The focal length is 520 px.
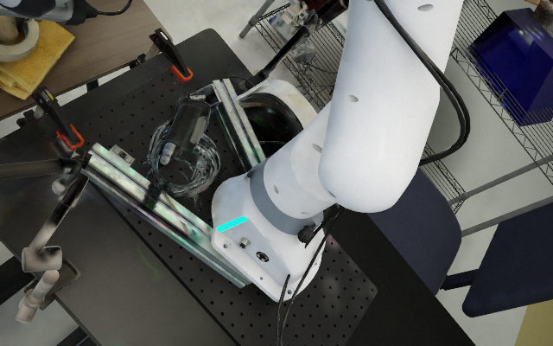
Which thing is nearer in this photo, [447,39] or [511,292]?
[447,39]

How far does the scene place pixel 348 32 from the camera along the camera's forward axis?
53.6cm

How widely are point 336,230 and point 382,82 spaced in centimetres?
58.8

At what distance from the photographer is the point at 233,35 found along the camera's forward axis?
88.53 inches

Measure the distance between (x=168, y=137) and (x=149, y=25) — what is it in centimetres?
35.7

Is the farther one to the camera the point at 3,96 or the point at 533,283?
the point at 533,283

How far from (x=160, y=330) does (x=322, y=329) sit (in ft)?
0.991

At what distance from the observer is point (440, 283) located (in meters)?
1.629

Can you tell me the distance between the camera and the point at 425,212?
67.05 inches

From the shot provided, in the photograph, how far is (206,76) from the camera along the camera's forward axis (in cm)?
104.7

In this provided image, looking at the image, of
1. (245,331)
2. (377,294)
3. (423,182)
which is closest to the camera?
(245,331)

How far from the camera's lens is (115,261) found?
804 mm

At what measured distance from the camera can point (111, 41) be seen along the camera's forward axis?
1039mm

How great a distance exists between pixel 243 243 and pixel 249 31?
1.675 meters

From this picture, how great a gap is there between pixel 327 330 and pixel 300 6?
23.35 inches

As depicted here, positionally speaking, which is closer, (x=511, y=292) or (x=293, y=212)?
(x=293, y=212)

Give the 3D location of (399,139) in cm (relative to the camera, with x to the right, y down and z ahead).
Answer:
(12.7, -3.4, 53.9)

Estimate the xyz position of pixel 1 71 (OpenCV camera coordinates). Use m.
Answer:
(-0.462, -0.170, 0.877)

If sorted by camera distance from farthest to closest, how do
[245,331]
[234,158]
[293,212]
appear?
[234,158], [245,331], [293,212]

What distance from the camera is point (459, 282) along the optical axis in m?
1.646

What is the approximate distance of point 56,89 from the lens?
935mm

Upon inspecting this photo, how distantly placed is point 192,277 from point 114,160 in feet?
0.734

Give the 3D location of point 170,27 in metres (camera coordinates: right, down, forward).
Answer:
(-0.421, -0.579, 2.078)
